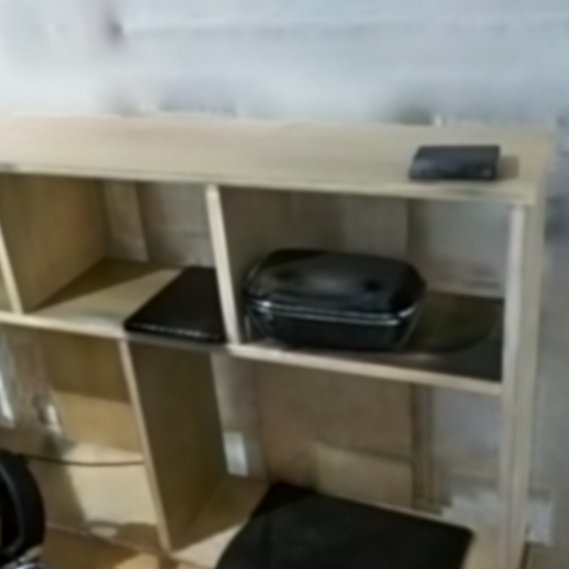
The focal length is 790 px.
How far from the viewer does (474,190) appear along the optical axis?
0.904m

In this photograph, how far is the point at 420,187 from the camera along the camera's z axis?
929mm

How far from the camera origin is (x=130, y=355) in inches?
49.71

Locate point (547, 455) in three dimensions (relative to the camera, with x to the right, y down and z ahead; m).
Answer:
(0.460, 0.298, 1.371)

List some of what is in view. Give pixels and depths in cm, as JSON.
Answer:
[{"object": "black case", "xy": [320, 299], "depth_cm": 107.7}, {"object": "black headphones", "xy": [28, 516], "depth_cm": 124.0}]

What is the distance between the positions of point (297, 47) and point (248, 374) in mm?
646

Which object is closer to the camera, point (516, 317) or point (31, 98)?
point (516, 317)

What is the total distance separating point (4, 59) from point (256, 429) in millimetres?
851

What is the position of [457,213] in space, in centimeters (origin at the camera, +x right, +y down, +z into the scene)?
(27.2, -11.2, 123.9)

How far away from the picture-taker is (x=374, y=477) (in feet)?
4.888

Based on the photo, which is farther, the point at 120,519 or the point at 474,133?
the point at 120,519

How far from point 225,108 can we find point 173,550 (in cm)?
79.6

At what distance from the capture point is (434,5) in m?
1.114

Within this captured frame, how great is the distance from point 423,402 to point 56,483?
2.578 ft

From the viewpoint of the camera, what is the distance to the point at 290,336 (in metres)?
1.133

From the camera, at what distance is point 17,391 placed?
186.6cm

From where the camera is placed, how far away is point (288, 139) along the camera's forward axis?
1145 mm

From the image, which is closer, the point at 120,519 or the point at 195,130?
the point at 195,130
